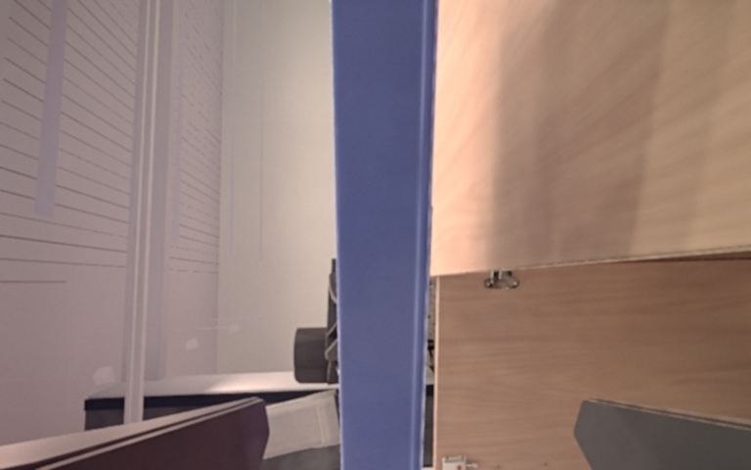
How far is the spot at pixel (371, 136) displaced sideways from the gripper fingers? Reply in plain English.
Estimate: 1.3 centimetres left.

If I'm the end effector, what's the offset to the blue folder at (373, 268) from my fingertips? Reply in plain English.
1.2 centimetres left, 0.4 centimetres up and 6.4 centimetres forward to reach the blue folder at (373, 268).

Hey, is the spot at pixel (369, 296) within 4 centimetres of your fingertips right now? (Y/N)
N

